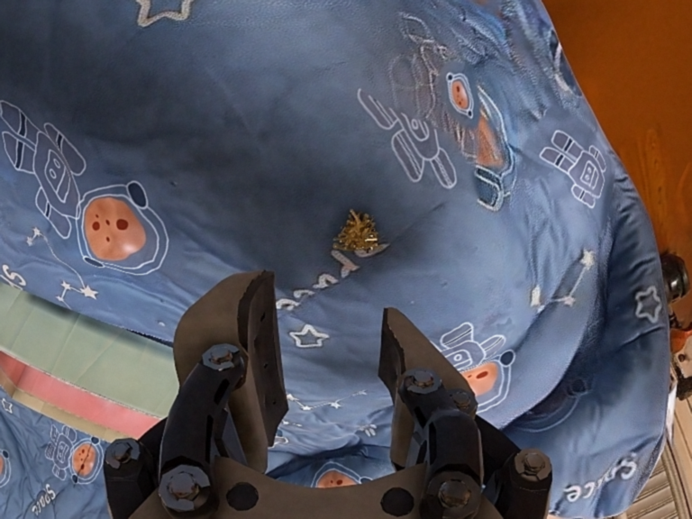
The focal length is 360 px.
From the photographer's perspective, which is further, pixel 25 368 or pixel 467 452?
pixel 25 368

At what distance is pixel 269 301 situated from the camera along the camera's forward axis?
3.96 inches

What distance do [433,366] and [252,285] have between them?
54mm

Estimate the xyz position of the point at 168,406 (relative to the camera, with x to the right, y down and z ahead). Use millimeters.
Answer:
(-121, 101, 209)

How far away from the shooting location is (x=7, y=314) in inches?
7.05

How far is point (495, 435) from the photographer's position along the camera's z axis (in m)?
0.07

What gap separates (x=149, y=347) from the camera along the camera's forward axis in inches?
9.07

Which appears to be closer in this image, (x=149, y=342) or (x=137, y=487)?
(x=137, y=487)

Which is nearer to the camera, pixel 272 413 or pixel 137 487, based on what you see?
pixel 137 487

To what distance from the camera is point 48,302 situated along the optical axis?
0.20 metres

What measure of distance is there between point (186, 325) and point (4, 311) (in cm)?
24.1

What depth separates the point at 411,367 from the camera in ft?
0.30

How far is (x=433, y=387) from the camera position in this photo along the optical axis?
7.5 centimetres

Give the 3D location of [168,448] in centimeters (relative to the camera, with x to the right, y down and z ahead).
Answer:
(-3.0, 3.2, 5.0)

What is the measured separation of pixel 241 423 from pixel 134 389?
18.1 cm

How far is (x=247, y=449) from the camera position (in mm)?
82

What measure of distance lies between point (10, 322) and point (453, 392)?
0.29m
